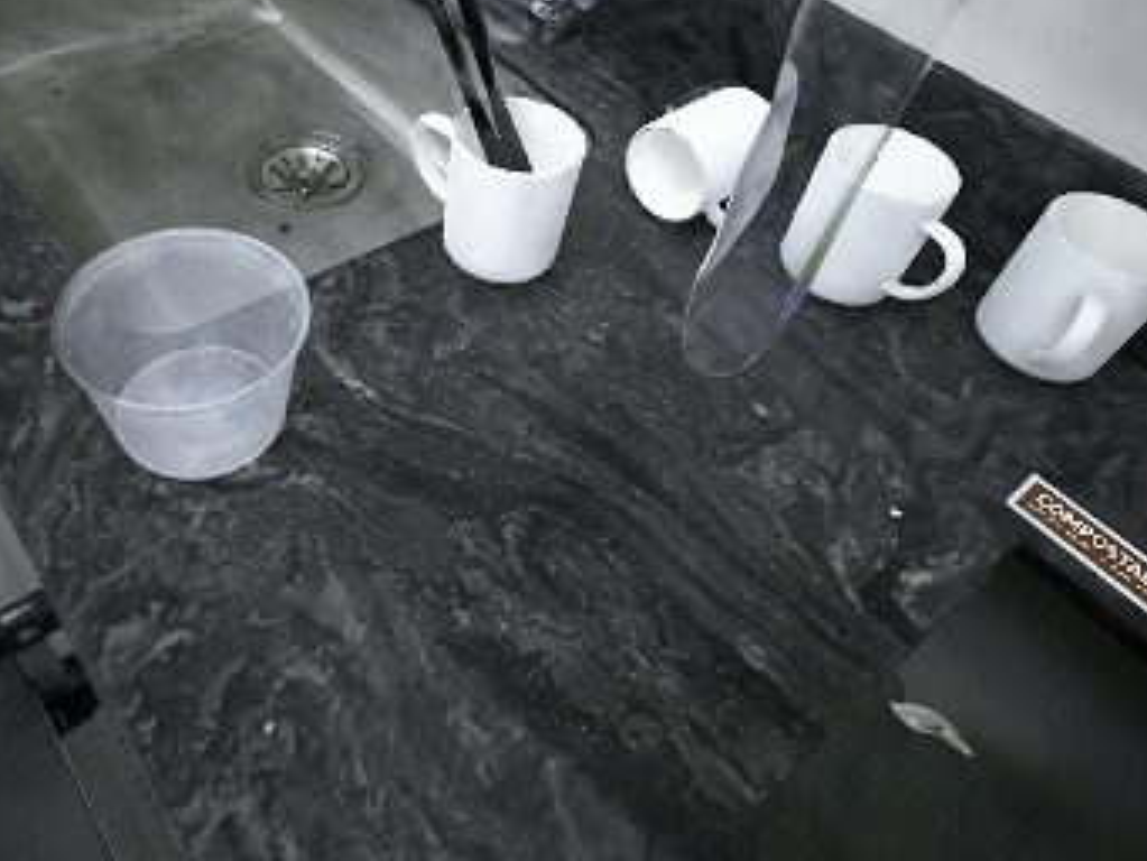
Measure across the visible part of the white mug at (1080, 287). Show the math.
Real size ≈ 7.8 cm
Edges: (1028, 235), (1129, 337)
Size in the image = sqrt((1129 - 1028)^2 + (337 - 235)^2) = 144 px
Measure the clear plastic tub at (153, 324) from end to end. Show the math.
Real size ≈ 12.6 cm
Edges: (123, 242), (272, 443)
Size in the image = sqrt((272 - 123)^2 + (443 - 242)^2) = 250 px
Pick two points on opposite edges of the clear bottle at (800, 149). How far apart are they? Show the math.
Real size ≈ 5.8 cm
Edges: (760, 129), (864, 181)
Size in the image = sqrt((864 - 760)^2 + (181 - 129)^2) = 116 px
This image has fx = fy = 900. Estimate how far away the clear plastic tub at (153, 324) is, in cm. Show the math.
Distance from the camera = focal length * real size / size in the image = 900 * 12.6 / 250 = 45.4 cm
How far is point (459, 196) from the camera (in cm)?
53.3
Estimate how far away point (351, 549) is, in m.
0.435
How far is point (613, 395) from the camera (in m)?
0.516
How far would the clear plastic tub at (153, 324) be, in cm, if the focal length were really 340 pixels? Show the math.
Distance from the camera = focal length * real size / size in the image = 340 * 12.6 / 250 = 17.1 cm
